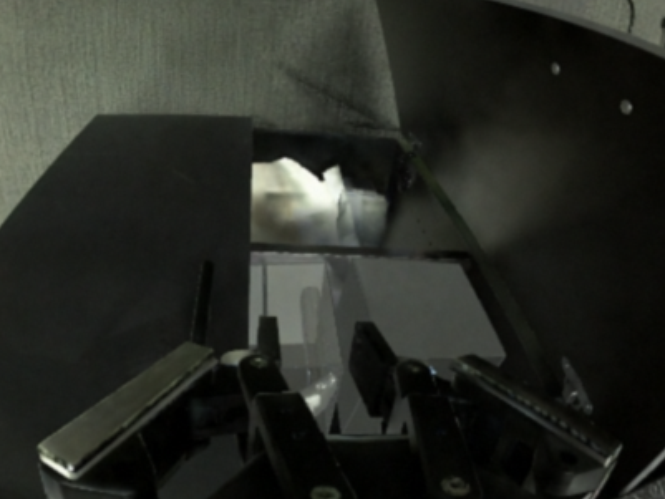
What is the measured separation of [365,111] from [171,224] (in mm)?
582

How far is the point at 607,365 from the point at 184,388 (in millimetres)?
314

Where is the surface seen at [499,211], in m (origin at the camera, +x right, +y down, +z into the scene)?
(0.186, -0.040, 0.449)

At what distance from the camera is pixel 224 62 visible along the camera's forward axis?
30.93 inches

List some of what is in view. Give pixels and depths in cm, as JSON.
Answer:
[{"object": "open cabinet door", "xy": [616, 148], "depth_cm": 22.4}]

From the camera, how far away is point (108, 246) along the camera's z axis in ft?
1.33

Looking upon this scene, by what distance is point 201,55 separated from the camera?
0.77 metres

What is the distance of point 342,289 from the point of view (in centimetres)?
53.7

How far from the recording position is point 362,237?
88.6 cm

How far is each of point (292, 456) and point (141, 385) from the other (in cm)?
4.0

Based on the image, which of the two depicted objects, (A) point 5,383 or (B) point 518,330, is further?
(B) point 518,330

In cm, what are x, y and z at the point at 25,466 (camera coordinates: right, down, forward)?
(-19.8, 15.1, 20.7)

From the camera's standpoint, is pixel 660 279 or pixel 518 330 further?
pixel 518 330

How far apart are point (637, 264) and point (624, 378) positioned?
0.291ft

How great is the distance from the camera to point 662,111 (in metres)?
0.17

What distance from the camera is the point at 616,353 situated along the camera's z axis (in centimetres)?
26.5

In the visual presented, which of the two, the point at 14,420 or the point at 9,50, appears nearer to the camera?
the point at 14,420

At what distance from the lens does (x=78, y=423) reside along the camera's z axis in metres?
0.07
